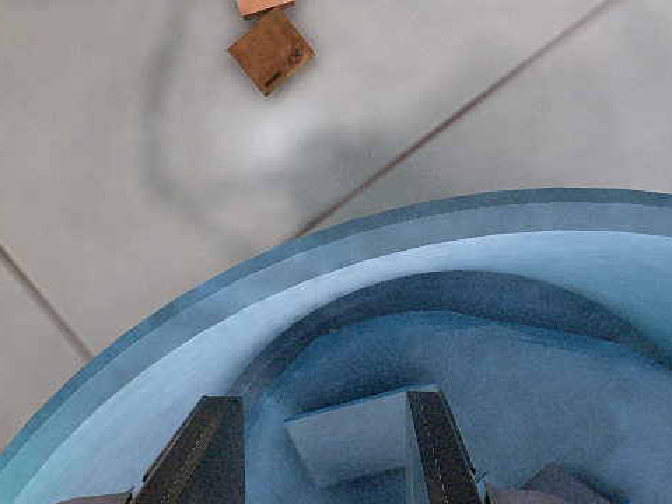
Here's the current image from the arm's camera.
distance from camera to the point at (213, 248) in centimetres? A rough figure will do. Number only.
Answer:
23
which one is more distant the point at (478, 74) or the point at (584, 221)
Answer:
point at (478, 74)
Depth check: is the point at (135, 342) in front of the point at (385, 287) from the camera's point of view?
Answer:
Yes
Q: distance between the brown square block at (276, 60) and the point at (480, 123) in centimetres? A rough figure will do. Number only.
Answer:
9
